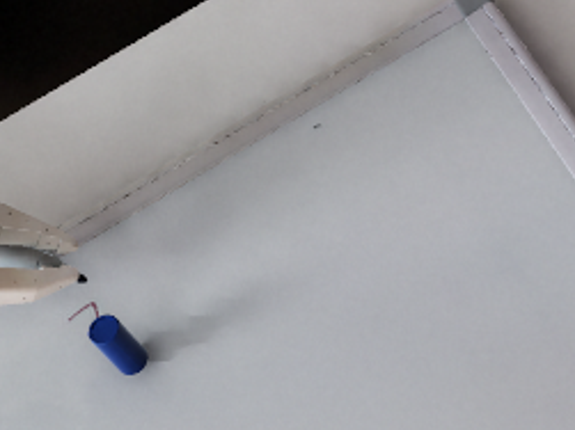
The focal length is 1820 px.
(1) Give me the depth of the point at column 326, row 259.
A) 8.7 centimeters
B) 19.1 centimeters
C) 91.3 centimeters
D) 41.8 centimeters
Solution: C
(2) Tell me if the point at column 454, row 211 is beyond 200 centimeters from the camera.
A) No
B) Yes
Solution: A
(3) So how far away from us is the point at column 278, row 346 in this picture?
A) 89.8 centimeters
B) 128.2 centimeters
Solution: A
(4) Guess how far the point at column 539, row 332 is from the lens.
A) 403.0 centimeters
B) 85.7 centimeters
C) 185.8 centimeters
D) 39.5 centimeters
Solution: B
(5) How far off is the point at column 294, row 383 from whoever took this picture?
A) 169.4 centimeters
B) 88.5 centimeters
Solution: B
